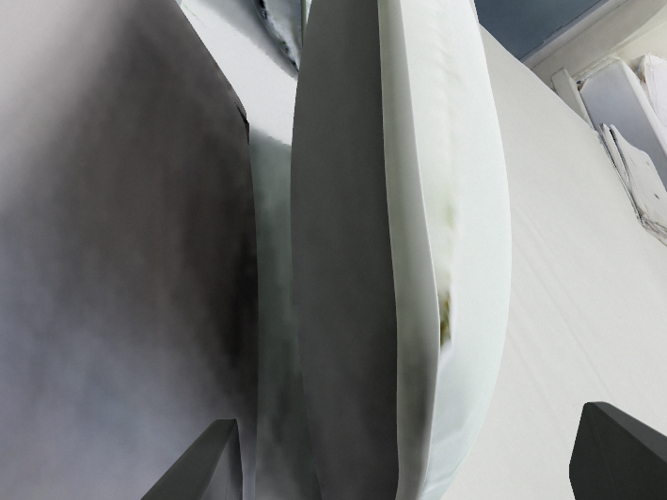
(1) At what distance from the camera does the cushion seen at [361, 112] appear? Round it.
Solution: It's roughly 4 inches from the lens.
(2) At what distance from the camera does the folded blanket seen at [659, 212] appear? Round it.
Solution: It's roughly 62 inches from the lens.
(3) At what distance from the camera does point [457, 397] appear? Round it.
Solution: It's roughly 3 inches from the lens.
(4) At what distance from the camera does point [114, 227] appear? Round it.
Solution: It's roughly 8 inches from the lens.
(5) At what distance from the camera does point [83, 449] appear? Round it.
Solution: It's roughly 7 inches from the lens.
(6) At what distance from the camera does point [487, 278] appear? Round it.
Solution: It's roughly 4 inches from the lens.
